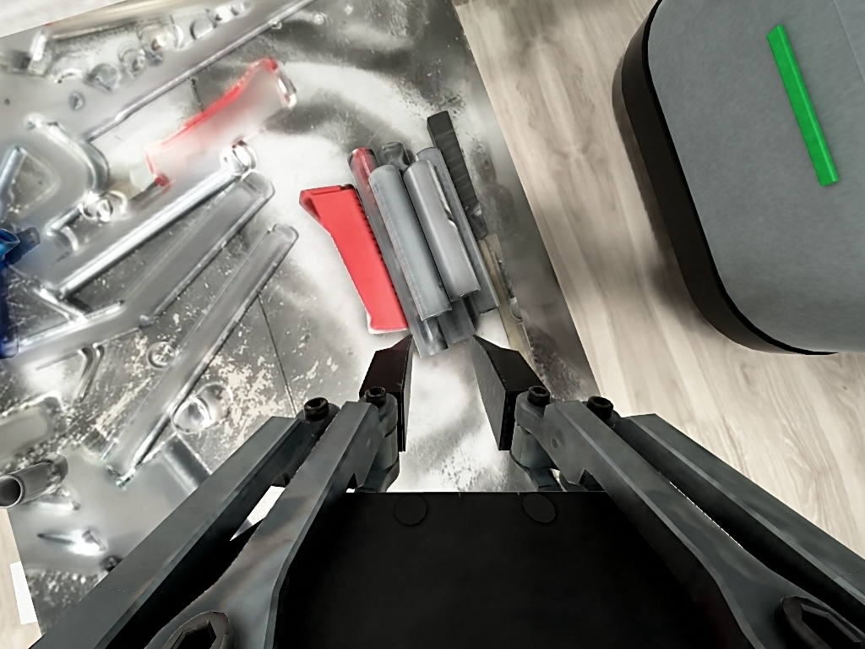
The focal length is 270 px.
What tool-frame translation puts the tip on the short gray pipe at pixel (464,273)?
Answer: 1.7 cm to the right, 2.4 cm up, 5.0 cm forward
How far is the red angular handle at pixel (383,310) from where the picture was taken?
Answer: 19.2 cm
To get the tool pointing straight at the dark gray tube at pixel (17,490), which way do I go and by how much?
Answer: 29.5 cm to the left, 12.2 cm down
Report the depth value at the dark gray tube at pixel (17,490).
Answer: 19.0 cm
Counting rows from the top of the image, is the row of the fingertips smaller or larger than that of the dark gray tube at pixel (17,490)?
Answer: smaller
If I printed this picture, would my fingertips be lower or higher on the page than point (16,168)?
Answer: lower
